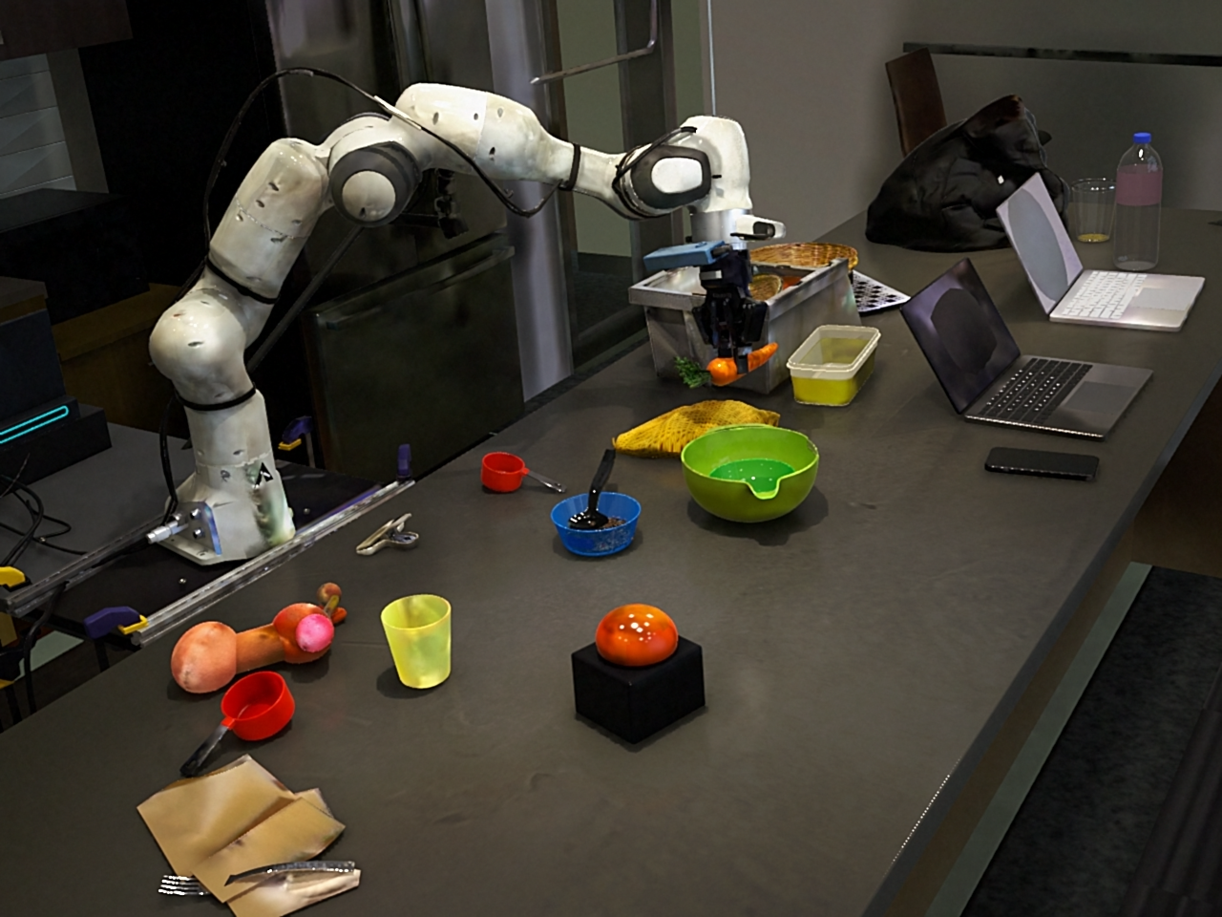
**Question:** Quick one: is the black box at x=646, y=693 under 0.2 meters wide? True or false?
**Answer:** True.

**Question:** Okay, the black spoon versus the black box at x=646, y=693: which one's closer to the camera? Tell me briefly.
**Answer:** Looks like the black box.

**Question:** Based on this photo, what's the distance between the brown paper napkins at x=244, y=801 and the red measuring cup at x=497, y=464? Roughly is fine. Tell me briefly.
**Answer:** Estimated: 0.8 meters.

**Question:** If you measured from the camera, would the red measuring cup at x=497, y=464 or the brown paper napkins at x=244, y=801 be closer? Answer in a sentence.
**Answer:** The closer one is the brown paper napkins.

**Question:** What distance is there between the carrot at x=725, y=375 and the laptop at x=1020, y=394? Roughly is fine. Tell me briefly.
**Answer:** Around 0.6 meters, point to point.

**Question:** Estimate the distance that separates the black spoon at x=604, y=465 and the black box at x=646, y=693. Roughly is fine. Tell me briefly.
**Answer:** Estimated: 0.6 meters.

